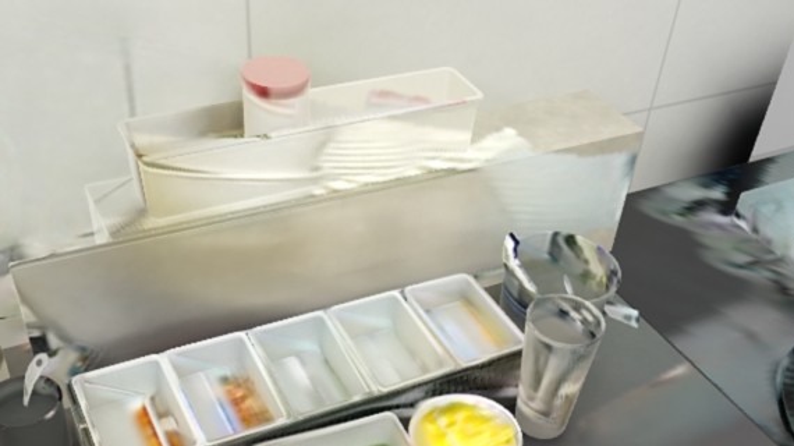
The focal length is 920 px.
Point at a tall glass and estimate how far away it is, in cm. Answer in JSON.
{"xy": [562, 344], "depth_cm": 90.2}
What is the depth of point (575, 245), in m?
1.132
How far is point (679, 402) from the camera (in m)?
1.077
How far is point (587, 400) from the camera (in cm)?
106.4
